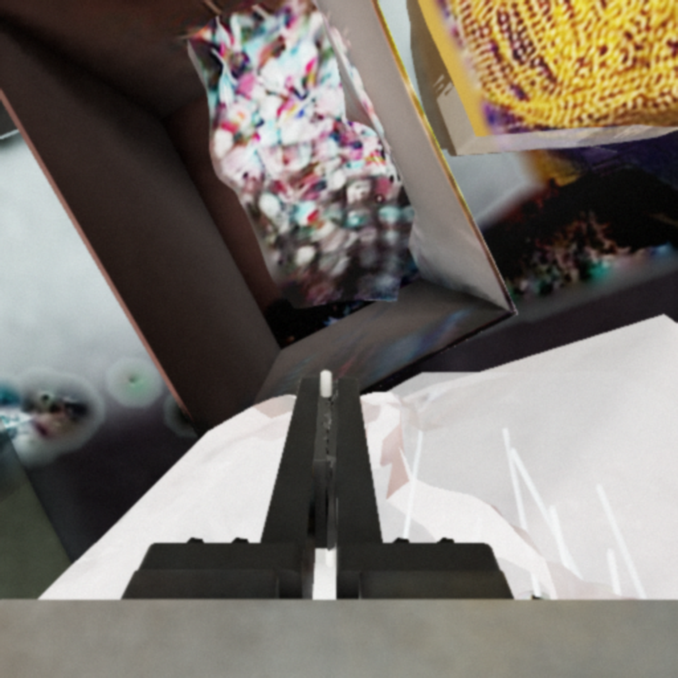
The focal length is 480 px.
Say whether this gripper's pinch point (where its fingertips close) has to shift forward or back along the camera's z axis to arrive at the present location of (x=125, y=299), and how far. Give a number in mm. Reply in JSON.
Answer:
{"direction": "forward", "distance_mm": 257}

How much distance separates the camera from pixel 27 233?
2.837ft

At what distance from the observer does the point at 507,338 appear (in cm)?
90.7

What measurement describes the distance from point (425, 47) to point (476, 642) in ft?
2.232

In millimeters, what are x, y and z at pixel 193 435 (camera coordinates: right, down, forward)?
(-283, 188, 943)

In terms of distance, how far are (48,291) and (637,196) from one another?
107.6cm

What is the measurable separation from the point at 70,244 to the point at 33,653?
0.945 metres

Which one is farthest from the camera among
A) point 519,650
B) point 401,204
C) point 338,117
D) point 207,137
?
point 207,137

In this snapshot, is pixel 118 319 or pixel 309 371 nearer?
pixel 309 371

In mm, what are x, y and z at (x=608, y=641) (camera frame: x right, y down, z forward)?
(35, 39, 63)

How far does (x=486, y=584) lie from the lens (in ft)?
0.247

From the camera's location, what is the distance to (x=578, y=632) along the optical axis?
64 millimetres

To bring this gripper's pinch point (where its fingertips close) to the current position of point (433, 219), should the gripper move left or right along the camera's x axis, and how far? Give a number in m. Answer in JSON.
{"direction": "right", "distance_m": 0.113}

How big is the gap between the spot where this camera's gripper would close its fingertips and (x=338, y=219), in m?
0.512

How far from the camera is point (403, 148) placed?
526mm

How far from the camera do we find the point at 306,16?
61.5cm

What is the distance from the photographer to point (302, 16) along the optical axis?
2.011ft

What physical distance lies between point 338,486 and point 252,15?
651 mm

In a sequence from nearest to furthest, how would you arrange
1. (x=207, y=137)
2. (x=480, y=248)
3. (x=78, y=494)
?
(x=480, y=248) → (x=207, y=137) → (x=78, y=494)

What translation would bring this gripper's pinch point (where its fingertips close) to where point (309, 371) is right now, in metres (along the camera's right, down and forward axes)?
(-0.035, 0.015, 0.459)

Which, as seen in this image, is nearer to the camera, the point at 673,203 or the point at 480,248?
the point at 480,248

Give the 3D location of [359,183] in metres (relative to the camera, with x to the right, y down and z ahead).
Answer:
(0.027, -0.205, 0.637)

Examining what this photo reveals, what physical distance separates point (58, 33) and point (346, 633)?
0.628 meters

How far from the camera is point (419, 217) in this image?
2.109ft

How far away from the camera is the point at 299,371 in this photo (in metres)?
0.651

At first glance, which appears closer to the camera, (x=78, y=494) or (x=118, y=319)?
(x=118, y=319)

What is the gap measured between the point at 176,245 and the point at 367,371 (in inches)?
12.12
